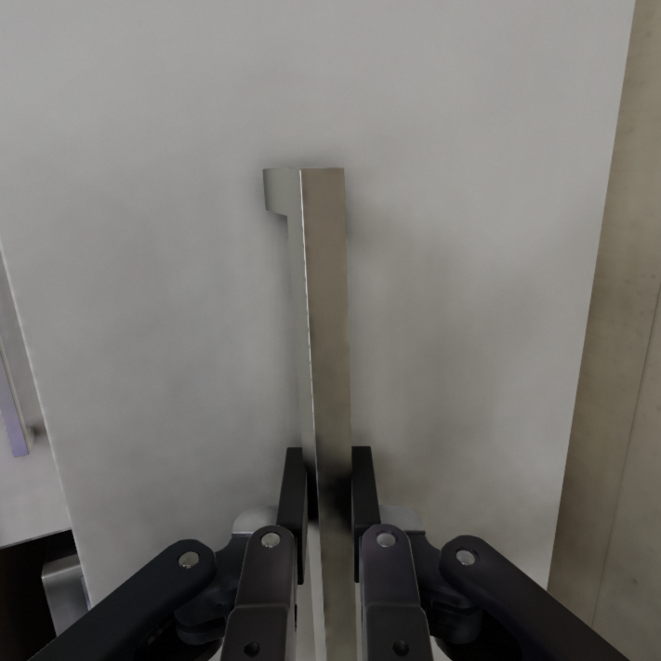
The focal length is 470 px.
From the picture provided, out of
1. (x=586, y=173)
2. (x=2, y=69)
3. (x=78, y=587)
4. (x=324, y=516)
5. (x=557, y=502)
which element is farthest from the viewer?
(x=78, y=587)

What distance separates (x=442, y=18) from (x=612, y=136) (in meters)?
0.091

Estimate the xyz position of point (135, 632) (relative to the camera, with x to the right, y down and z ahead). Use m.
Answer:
(-0.039, 0.061, 0.096)

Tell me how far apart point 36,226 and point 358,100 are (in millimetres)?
97

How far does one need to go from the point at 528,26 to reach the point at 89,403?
0.186 meters

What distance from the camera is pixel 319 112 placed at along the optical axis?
13.8 centimetres

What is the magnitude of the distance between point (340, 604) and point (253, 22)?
7.02 inches

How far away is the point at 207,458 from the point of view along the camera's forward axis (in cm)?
15.7

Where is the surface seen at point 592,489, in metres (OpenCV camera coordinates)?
(0.424, 0.257, 0.763)

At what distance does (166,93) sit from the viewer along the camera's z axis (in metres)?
0.121

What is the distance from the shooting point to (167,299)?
0.448ft

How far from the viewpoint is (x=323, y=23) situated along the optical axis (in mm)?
131

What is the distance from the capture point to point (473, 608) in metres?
0.111

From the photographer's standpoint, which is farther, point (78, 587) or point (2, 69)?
point (78, 587)

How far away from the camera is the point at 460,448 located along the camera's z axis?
205 millimetres

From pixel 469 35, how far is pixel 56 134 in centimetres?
12.7

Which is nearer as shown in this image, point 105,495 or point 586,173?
point 105,495

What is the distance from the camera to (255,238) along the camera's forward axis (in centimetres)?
14.1

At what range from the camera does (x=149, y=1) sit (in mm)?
113

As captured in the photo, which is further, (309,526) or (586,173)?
(586,173)

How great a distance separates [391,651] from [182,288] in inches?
4.04

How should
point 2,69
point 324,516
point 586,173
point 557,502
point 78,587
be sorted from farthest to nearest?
1. point 78,587
2. point 557,502
3. point 586,173
4. point 324,516
5. point 2,69

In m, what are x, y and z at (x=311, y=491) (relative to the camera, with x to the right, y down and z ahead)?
(-0.006, 0.049, 0.144)
